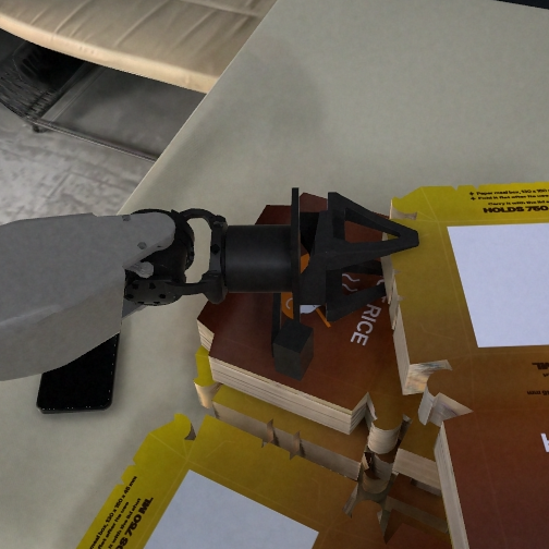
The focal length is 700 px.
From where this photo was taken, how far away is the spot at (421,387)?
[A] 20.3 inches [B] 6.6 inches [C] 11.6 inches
A
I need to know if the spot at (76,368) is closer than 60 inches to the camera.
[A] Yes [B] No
A
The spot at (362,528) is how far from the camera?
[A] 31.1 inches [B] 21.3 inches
B
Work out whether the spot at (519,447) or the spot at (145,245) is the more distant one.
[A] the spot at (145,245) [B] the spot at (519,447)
A
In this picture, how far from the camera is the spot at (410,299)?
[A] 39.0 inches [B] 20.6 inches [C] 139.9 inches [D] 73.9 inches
B
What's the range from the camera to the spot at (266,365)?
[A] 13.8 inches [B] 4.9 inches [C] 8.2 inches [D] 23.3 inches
D
